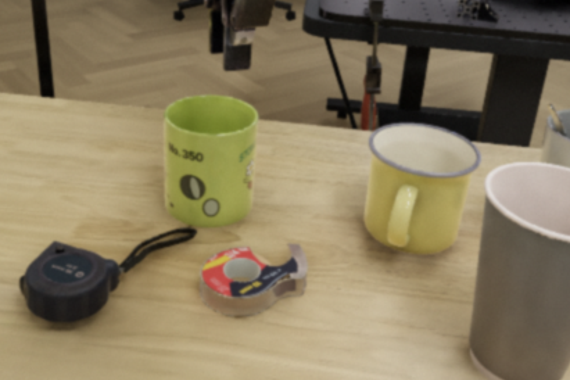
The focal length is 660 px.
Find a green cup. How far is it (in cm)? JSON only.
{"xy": [221, 131], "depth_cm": 64.2}
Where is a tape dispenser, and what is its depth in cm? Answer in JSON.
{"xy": [257, 293], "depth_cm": 49.2}
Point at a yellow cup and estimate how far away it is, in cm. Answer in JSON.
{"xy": [419, 185], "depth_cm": 54.3}
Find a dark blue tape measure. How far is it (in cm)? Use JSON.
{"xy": [81, 289], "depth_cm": 46.1}
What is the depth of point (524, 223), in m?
0.384
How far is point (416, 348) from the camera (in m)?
0.475
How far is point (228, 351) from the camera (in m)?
0.462
